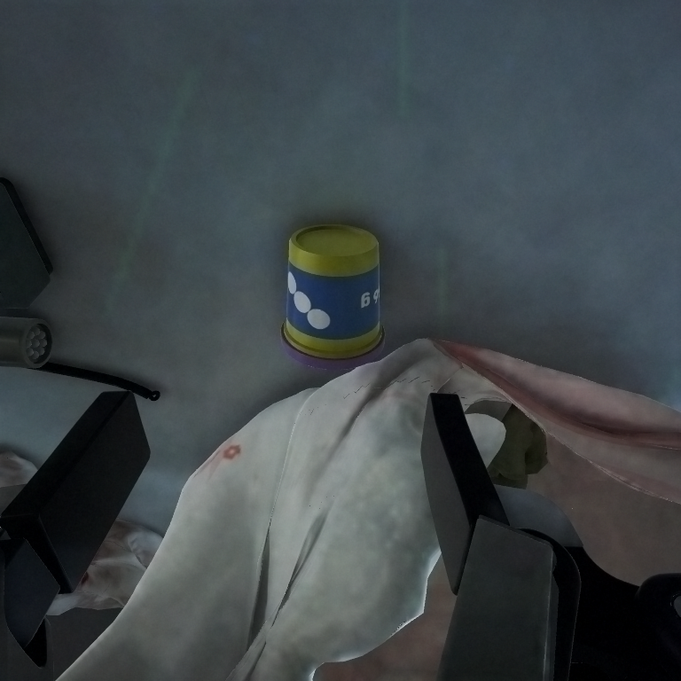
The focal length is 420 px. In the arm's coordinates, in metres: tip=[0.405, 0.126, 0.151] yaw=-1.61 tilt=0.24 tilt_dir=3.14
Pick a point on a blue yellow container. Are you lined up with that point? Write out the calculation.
Blue yellow container: pixel (346, 260)
Going straight down, the gripper lands at: (305, 208)
Error right in the picture ≈ 0.018 m
Error up in the picture ≈ -0.002 m
Picture right, in the arm's axes = (cos(yaw), sin(yaw)) = (cos(-1.61), sin(-1.61)) = (-0.039, -0.999)
Picture up, in the arm's axes = (-sin(yaw), cos(yaw)) = (0.999, -0.039)
Move = error right × picture right + error up × picture up = 0.018 × (-0.039, -0.999) + (-0.002) × (0.999, -0.039) = (-0.003, -0.018) m
Target = tip + move = (0.405, 0.126) + (-0.003, -0.018) = (0.402, 0.108) m
Length of the move = √((-0.003)² + (-0.018)²) = 0.018 m
Lined up (within 0.02 m)? 0.018 < 0.02, so yes
